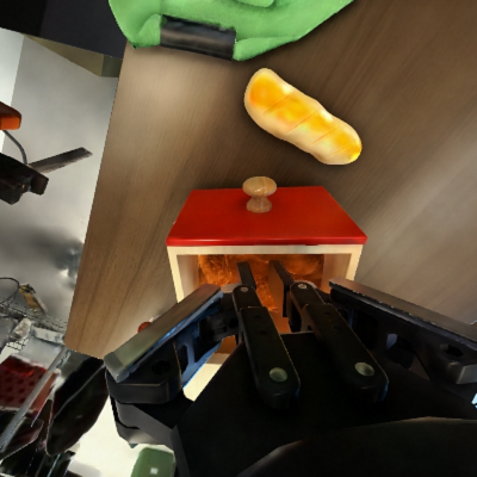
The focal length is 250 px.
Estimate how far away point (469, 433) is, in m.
0.037
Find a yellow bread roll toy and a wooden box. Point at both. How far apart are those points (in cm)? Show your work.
Yellow bread roll toy: pixel (280, 113), depth ≈ 17.4 cm
Wooden box: pixel (290, 231), depth ≈ 14.5 cm
Offset across the image ≈ 8.4 cm
Depth offset = 17.4 - 14.5 = 2.9 cm
Distance = sqrt(offset across the image^2 + depth offset^2) = sqrt(8.4^2 + 2.9^2) = 8.9 cm
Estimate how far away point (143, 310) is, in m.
0.317
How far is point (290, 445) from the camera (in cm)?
4.1
